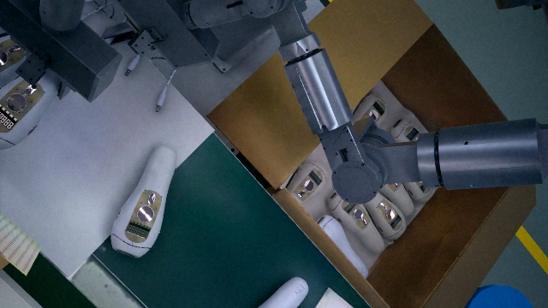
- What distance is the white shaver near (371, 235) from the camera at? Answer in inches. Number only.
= 56.8
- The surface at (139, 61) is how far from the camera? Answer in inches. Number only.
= 40.9
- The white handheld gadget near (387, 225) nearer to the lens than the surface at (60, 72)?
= No
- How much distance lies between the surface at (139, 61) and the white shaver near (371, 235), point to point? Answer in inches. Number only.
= 28.3
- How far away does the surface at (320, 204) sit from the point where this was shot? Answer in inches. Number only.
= 57.1
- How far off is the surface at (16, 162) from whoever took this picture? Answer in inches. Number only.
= 37.1
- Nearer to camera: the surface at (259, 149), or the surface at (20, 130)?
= surface at (20, 130)
